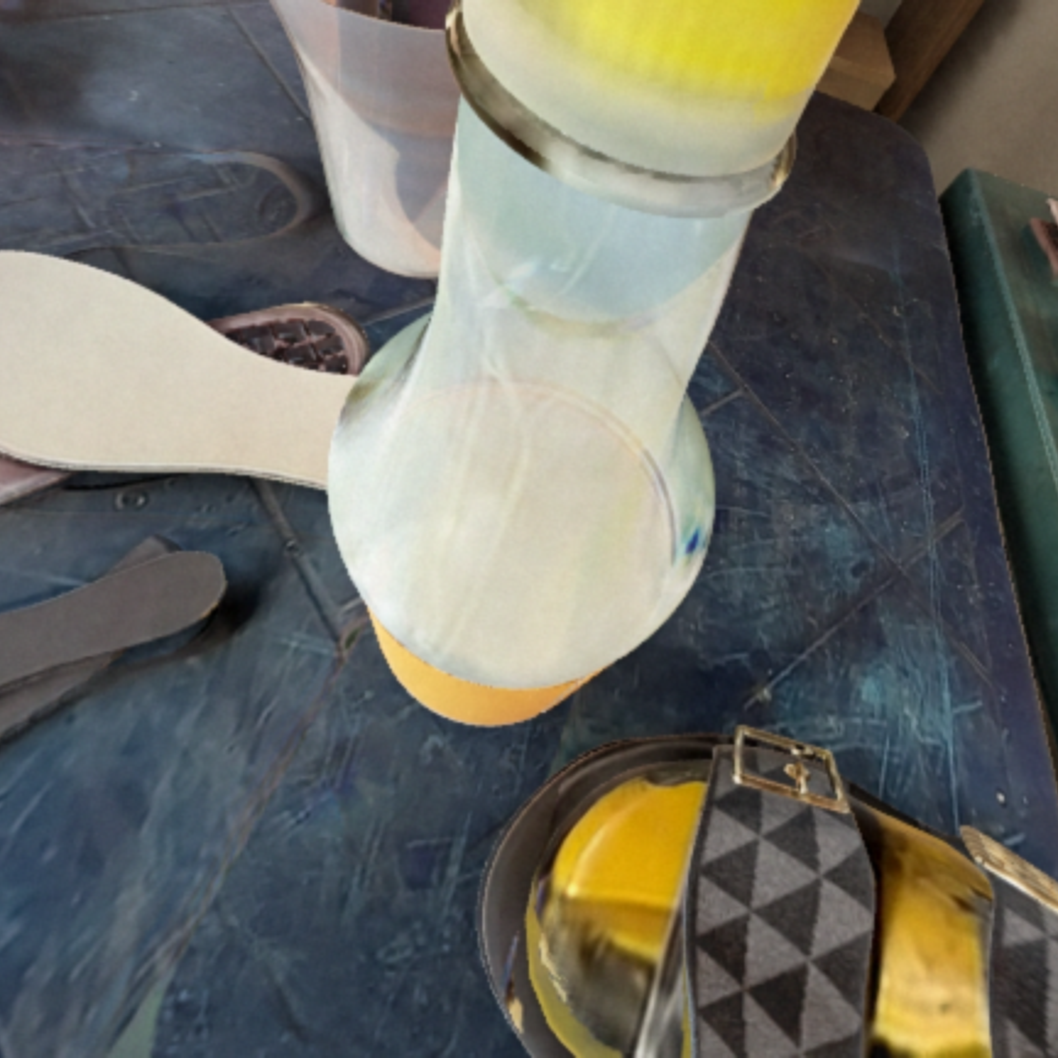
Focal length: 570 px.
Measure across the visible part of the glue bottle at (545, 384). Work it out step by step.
True span ≈ 6.3 cm
Edges: (389, 342), (702, 427)
Span in pixels = √((702 - 389)² + (427 - 342)²) = 324 px
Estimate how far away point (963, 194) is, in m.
0.505
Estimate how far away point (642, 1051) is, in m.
0.150
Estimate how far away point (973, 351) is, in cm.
46.1
